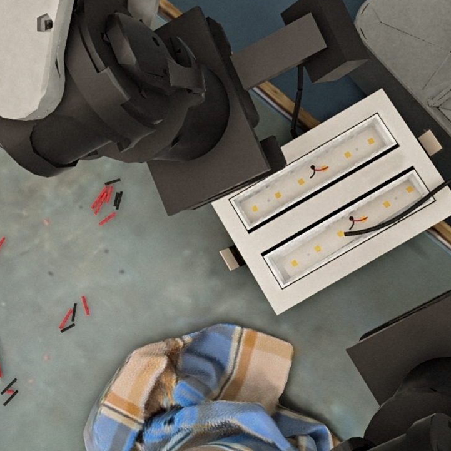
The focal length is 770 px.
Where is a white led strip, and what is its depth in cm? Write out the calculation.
Location: (318, 248)
Endpoints: (285, 269), (414, 186)
Size in the image = sqrt((414 - 285)^2 + (269 - 186)^2) = 153 px
Physical size: about 11.2 cm
Distance from the camera = focal length * physical size / size in the image = 770 * 11.2 / 153 = 56.4 cm
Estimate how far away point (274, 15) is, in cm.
146.2
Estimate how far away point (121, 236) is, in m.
0.618
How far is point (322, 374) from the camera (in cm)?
57.8
